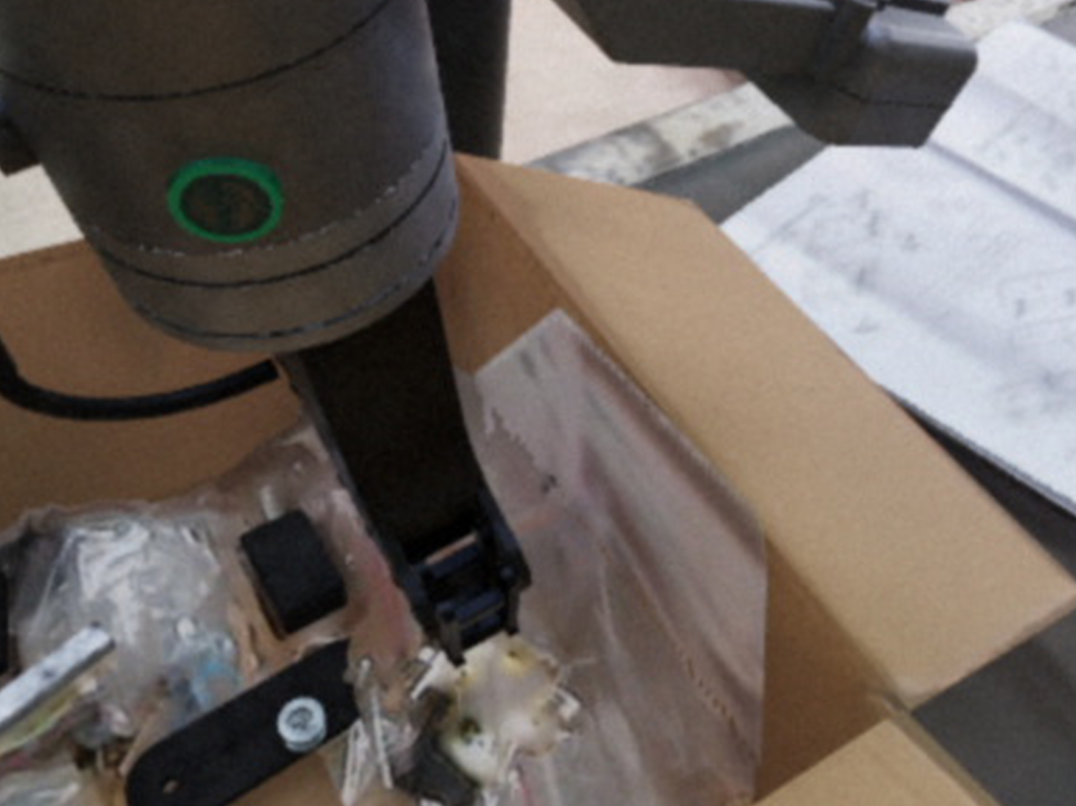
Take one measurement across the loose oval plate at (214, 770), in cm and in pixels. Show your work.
Real size ≈ 3.1 cm
Edges: (225, 702), (272, 777)
Apparent size = √((272 − 225)² + (777 − 702)²) = 89 px
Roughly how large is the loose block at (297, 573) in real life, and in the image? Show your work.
Real size ≈ 4.0 cm
Edges: (270, 519), (320, 619)
Apparent size = √((320 − 270)² + (619 − 519)²) = 112 px
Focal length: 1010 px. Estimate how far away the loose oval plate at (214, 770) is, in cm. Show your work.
Distance = focal length × real size / apparent size = 1010 × 3.1 / 89 = 35.2 cm
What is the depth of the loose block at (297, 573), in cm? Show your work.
Distance = focal length × real size / apparent size = 1010 × 4.0 / 112 = 36.1 cm
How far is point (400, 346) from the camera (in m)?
0.175
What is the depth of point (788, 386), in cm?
35.8
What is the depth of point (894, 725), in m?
0.247
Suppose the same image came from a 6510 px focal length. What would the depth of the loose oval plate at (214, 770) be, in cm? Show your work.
Distance = focal length × real size / apparent size = 6510 × 3.1 / 89 = 226.8 cm
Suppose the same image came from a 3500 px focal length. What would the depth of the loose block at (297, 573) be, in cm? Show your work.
Distance = focal length × real size / apparent size = 3500 × 4.0 / 112 = 125.0 cm
